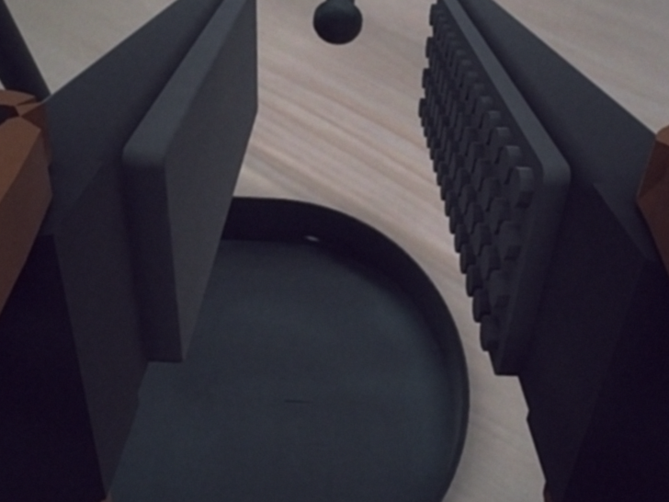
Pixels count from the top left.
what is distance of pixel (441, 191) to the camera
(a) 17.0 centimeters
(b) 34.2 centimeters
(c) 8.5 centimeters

(c) 8.5 centimeters

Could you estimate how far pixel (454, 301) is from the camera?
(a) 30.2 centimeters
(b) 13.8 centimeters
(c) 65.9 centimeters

(a) 30.2 centimeters

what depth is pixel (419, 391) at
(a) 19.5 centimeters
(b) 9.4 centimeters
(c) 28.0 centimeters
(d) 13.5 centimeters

(c) 28.0 centimeters

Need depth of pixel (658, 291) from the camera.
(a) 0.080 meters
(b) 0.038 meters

(b) 0.038 meters

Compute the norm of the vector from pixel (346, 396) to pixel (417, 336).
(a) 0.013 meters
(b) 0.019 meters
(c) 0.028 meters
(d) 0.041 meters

(d) 0.041 meters

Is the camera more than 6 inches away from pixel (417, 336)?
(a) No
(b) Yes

(b) Yes

